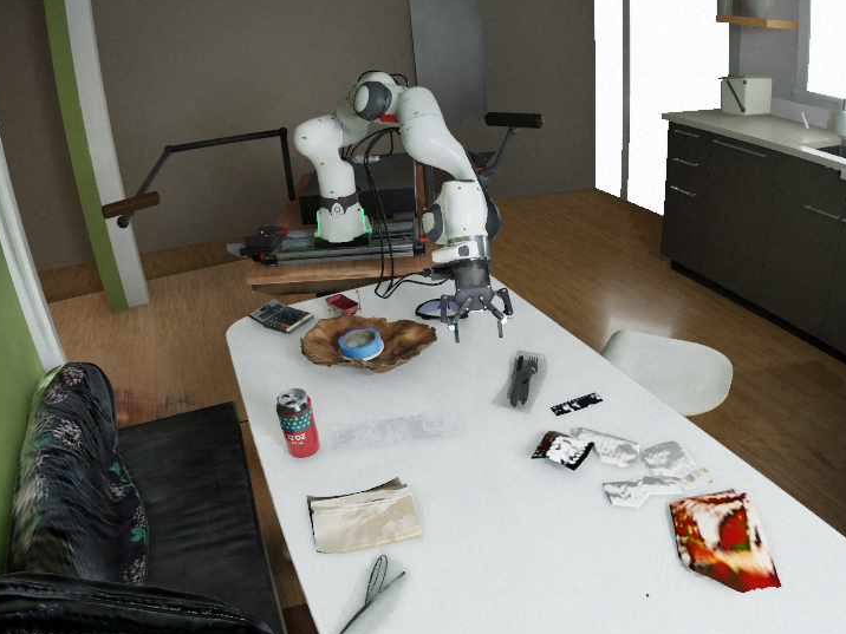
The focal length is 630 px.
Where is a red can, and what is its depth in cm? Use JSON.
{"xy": [297, 439], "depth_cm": 109.4}
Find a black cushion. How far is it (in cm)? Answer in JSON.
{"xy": [76, 497], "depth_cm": 108.5}
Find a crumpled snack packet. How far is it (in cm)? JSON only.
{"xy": [737, 559], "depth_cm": 79.2}
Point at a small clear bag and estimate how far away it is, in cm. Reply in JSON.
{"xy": [353, 626], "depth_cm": 76.4}
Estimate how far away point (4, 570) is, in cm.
91.3
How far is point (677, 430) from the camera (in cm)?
110.4
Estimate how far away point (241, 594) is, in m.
1.062
